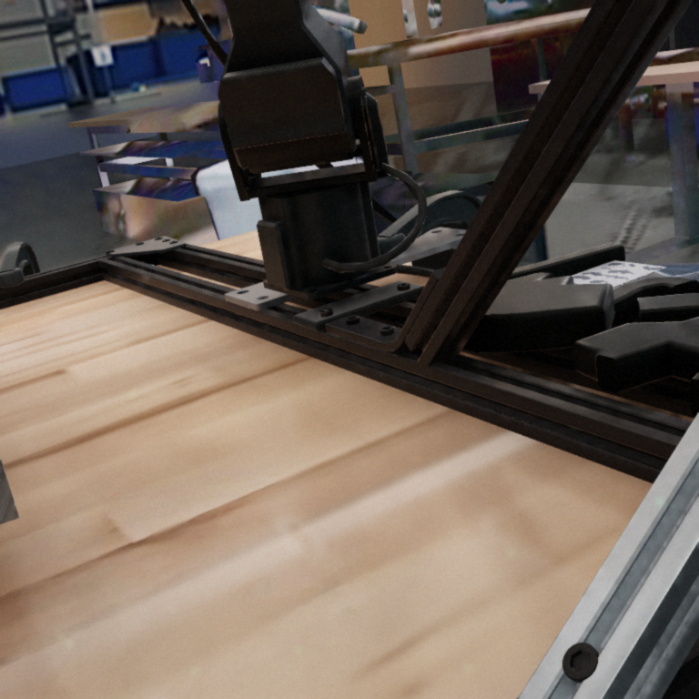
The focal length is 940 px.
Is point (202, 503) farther from the camera than point (461, 644), or is it the other way around? Point (202, 503).
Which of these is closer to the viewer: point (233, 364) or point (217, 443)? Point (217, 443).
How far do you reckon point (141, 511) is from point (233, 364)? About 18.4 centimeters.
Where along the depth axis is point (391, 426), counting from the camera? About 44.7 centimeters.
Estimate how far from the lens point (141, 511) is. About 40.6 centimeters.
